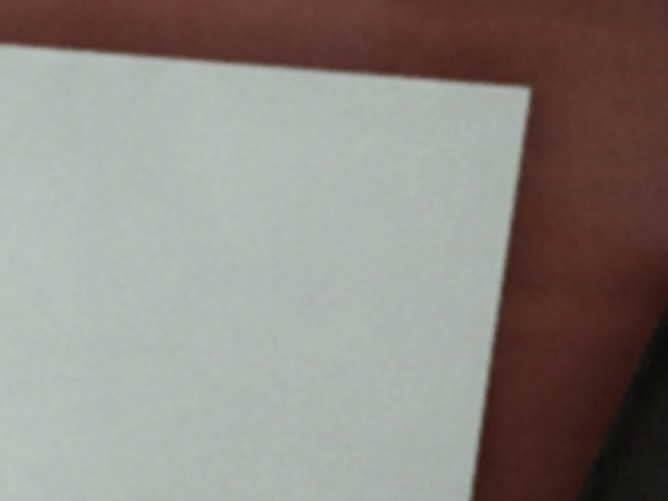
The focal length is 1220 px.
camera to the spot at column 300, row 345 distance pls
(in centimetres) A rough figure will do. 16 cm
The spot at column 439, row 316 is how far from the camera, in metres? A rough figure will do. 0.16 m
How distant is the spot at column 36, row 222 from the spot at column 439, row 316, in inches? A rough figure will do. 2 in
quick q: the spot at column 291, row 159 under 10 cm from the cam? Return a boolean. False
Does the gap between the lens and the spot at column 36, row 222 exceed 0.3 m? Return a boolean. False
